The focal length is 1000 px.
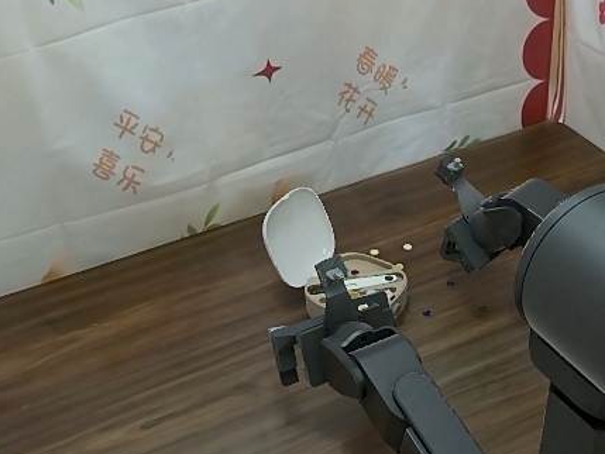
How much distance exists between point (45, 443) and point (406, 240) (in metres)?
0.564

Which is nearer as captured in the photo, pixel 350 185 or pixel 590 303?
pixel 590 303

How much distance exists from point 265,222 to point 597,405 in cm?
66.2

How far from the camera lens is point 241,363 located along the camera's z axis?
1245mm

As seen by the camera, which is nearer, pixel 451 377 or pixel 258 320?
pixel 451 377

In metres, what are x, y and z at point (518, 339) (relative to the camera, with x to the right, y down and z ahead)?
(0.272, 0.141, 1.247)

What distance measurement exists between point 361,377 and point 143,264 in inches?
20.29

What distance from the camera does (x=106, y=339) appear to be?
129.7 cm

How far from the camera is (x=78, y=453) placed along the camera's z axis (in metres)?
1.144

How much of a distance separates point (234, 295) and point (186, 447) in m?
0.267

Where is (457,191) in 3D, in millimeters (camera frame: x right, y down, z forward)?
(194, -45, 1242)

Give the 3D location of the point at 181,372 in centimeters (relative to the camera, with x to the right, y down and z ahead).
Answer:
(-14.9, 18.0, 123.8)

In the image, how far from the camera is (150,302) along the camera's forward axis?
135.0 centimetres

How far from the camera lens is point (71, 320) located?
4.364 feet

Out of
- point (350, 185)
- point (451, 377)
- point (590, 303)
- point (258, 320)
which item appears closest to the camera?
point (590, 303)

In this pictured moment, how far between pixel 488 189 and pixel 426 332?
0.337 metres

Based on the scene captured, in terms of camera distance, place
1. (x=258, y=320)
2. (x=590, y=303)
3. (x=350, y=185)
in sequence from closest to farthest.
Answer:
(x=590, y=303)
(x=258, y=320)
(x=350, y=185)

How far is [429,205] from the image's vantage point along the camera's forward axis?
1.492 m

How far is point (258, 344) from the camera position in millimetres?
1270

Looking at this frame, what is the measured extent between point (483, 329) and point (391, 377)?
0.314 m

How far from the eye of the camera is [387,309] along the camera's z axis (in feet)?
3.738

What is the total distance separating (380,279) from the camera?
1.288 metres
